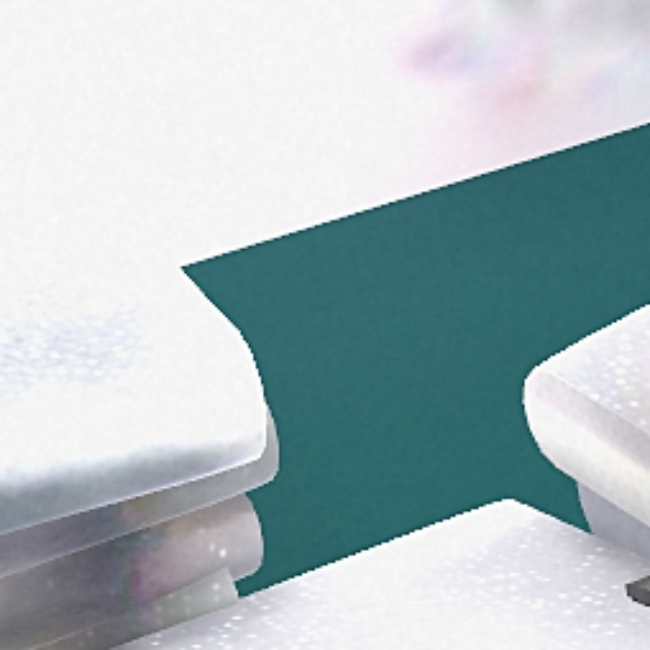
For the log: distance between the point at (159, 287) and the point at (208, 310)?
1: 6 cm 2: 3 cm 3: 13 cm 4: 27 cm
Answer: 2
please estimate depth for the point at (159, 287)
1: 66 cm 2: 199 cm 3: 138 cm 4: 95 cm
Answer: 3
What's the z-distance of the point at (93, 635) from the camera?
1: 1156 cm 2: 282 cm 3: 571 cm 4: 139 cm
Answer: 4
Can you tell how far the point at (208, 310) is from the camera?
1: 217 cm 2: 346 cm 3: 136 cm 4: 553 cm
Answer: 3
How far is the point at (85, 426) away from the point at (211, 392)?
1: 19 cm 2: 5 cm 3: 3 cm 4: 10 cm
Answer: 2
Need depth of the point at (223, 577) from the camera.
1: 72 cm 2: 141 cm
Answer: 2
